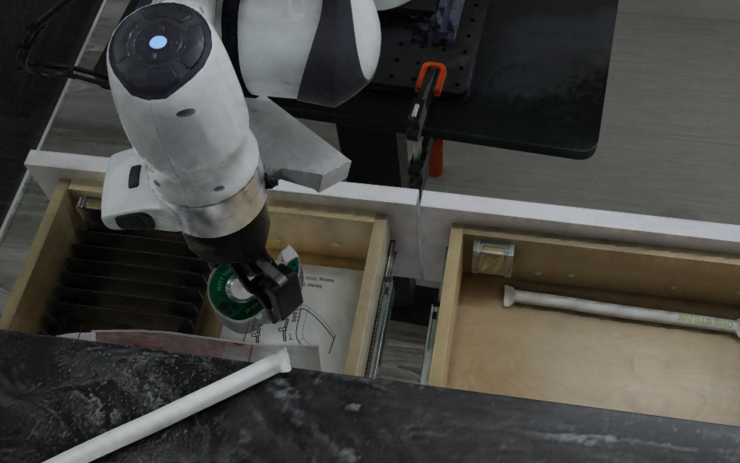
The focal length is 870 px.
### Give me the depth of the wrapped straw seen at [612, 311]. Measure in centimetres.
86.9 cm

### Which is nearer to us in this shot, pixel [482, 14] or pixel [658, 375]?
pixel [658, 375]

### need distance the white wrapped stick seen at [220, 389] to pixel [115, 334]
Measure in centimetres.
20.7 cm

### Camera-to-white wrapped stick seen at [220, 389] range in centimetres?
69.7 cm

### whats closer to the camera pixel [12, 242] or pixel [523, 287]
pixel [523, 287]

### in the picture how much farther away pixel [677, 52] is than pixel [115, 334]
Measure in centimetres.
110.2 cm

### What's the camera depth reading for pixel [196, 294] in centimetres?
90.0 cm

